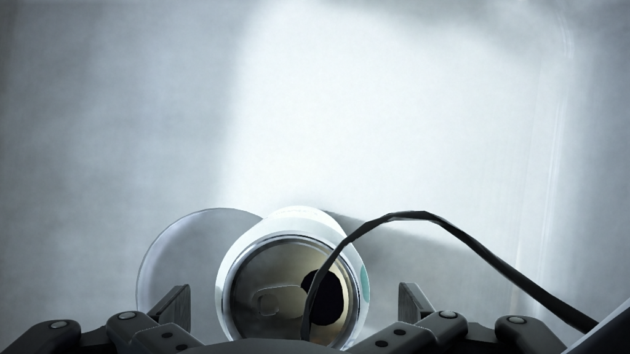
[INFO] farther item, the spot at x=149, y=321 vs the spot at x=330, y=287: spot at x=330, y=287
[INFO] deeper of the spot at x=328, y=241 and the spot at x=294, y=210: spot at x=294, y=210
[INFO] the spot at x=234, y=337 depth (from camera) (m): 0.18
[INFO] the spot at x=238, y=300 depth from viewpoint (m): 0.19
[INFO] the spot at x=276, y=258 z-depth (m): 0.19
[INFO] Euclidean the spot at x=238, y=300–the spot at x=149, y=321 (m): 0.05
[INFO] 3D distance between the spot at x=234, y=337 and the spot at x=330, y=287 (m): 0.04
